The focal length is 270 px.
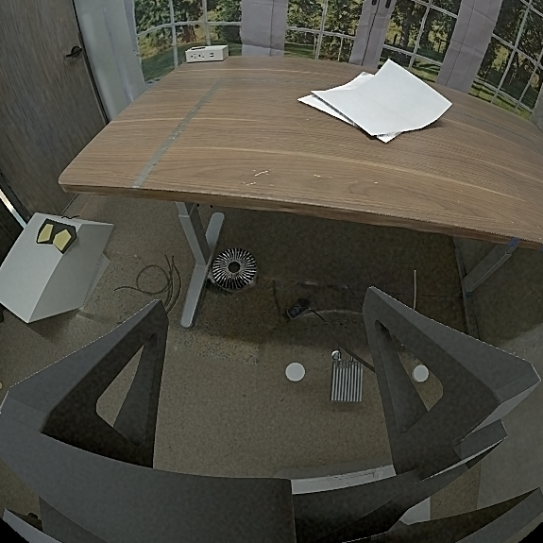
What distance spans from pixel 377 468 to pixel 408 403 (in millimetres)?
847

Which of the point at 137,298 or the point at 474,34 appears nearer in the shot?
the point at 474,34

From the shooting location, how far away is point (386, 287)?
1249 mm

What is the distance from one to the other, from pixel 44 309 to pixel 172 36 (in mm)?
1245

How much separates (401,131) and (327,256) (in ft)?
2.99

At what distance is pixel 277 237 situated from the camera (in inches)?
55.21

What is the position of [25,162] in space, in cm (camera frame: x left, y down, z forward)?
(150.8, -58.8, 105.5)

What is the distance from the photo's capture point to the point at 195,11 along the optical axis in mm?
577

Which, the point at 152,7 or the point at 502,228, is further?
the point at 152,7

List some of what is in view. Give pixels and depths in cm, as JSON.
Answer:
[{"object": "floor fan", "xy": [229, 273], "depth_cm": 119.7}, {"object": "light grey angular box", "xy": [43, 273], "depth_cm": 93.3}, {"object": "white small box", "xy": [199, 54], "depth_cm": 67.7}, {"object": "white paper", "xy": [392, 85], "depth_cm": 51.2}]

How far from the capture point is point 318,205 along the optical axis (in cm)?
34.9

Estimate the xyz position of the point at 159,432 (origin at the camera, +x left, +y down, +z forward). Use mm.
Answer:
(450, 672, 909)

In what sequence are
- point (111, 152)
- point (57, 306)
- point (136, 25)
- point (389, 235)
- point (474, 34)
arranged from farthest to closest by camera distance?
point (389, 235) → point (57, 306) → point (136, 25) → point (474, 34) → point (111, 152)

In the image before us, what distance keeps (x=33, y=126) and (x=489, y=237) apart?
209.2 centimetres

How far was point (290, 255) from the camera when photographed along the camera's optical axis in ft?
4.42

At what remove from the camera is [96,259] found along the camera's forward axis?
4.201 feet

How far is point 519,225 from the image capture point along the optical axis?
33.5 centimetres

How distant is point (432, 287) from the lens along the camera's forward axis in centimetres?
124.0
